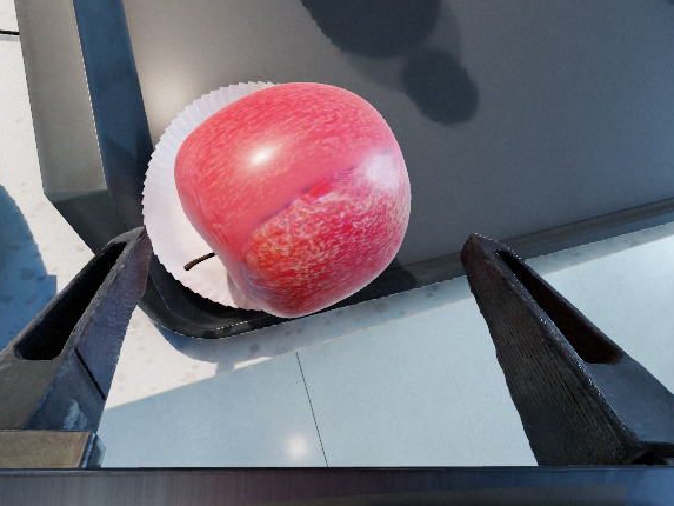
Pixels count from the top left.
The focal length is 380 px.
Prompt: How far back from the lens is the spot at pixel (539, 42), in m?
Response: 0.222 m

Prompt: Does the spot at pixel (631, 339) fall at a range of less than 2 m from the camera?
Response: Yep

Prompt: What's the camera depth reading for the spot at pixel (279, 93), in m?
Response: 0.114 m

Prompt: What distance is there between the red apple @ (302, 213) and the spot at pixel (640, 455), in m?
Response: 0.083 m

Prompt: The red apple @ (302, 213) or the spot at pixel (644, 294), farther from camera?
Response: The spot at pixel (644, 294)

